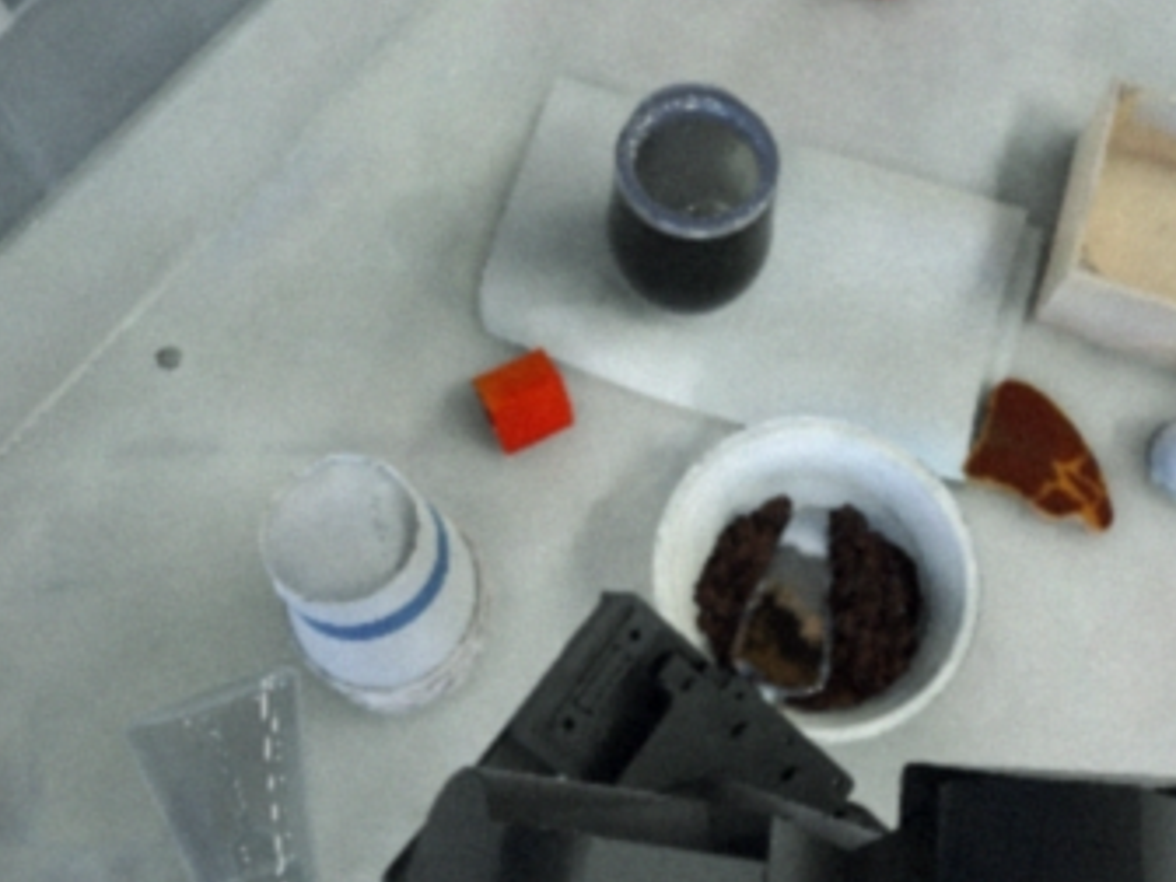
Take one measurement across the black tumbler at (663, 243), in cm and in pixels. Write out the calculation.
True size ≈ 8.4 cm
Edge pixels: (605, 237), (768, 255)
Size in the image = √((768 − 605)² + (255 − 237)²) = 164 px
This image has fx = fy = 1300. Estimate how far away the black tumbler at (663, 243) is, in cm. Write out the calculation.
Depth = focal length × true size ÷ size in the image = 1300 × 8.4 ÷ 164 = 66.6 cm
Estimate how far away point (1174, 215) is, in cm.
76.9
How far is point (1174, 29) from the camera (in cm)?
83.2
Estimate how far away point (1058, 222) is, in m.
0.766
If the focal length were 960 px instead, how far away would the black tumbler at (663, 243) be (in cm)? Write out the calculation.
Depth = focal length × true size ÷ size in the image = 960 × 8.4 ÷ 164 = 49.2 cm
